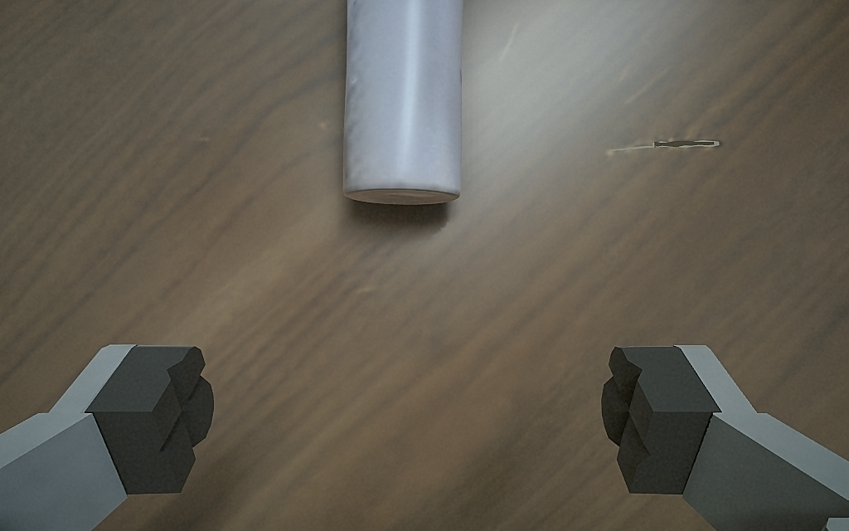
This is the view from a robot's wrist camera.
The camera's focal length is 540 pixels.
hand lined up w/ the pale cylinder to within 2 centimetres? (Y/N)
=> N
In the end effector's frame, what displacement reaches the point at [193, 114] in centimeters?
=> left by 7.3, up by 1.8, forward by 10.4
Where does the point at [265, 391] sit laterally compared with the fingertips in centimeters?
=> left by 4.8
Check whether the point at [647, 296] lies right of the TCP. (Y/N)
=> Y
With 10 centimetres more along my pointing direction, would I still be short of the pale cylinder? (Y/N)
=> N
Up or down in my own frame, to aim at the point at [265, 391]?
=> down
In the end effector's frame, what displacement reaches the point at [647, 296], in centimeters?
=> right by 7.5, down by 3.2, forward by 7.2
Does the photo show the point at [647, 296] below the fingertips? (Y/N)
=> N
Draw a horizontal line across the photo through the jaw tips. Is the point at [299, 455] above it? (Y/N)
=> N
